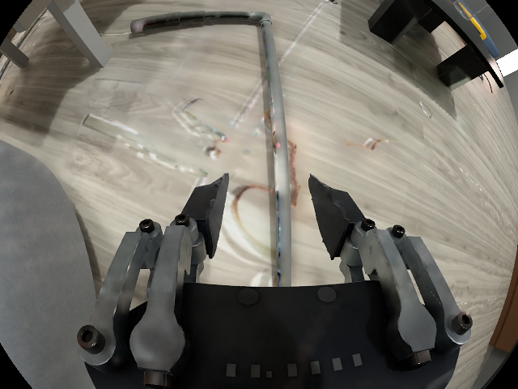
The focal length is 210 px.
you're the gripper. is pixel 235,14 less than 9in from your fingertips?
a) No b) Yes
a)
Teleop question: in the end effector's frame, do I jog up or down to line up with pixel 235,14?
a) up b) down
a)
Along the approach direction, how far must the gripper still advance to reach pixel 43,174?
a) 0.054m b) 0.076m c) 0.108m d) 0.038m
a)
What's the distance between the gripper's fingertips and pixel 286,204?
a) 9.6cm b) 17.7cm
b)
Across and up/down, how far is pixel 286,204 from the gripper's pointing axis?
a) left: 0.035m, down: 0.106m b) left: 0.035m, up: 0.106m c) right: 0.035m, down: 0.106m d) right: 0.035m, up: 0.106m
c)
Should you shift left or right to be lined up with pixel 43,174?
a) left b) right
a)
